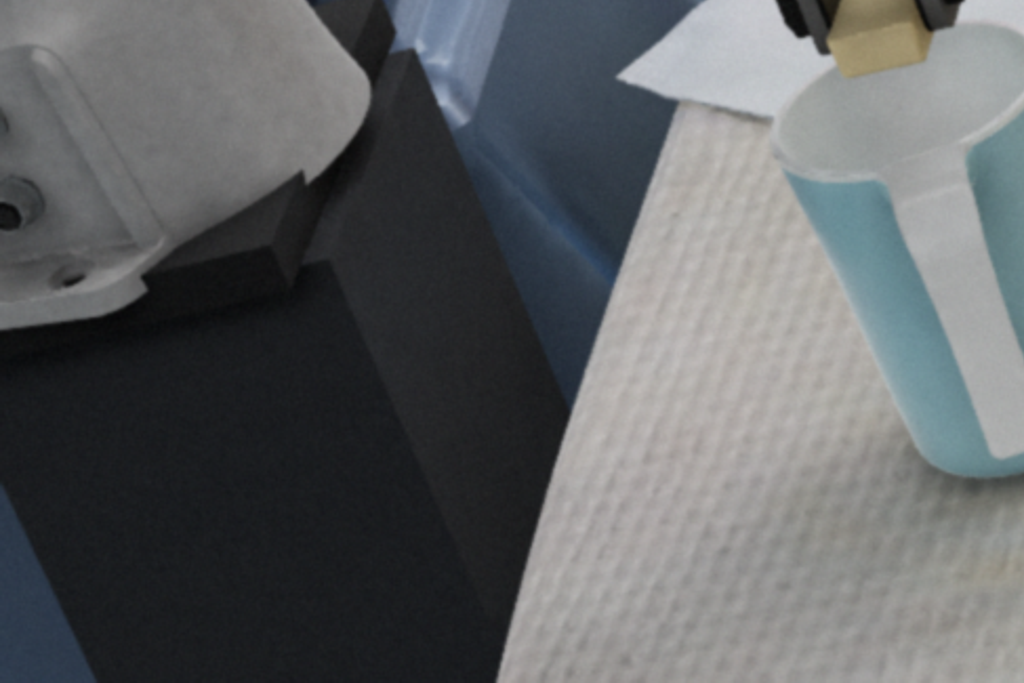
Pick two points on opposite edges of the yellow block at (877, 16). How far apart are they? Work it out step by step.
True size ≈ 2.4 cm
Endpoints: (830, 28), (916, 7)
Apparent size = √((916 − 830)² + (28 − 7)²) = 89 px
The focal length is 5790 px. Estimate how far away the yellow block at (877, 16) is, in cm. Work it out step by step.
Depth = focal length × true size ÷ apparent size = 5790 × 2.4 ÷ 89 = 156.1 cm
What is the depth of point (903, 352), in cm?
156.5
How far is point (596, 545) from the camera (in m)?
1.626
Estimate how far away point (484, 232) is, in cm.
199.5
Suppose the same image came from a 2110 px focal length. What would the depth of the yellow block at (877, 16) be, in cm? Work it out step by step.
Depth = focal length × true size ÷ apparent size = 2110 × 2.4 ÷ 89 = 56.9 cm
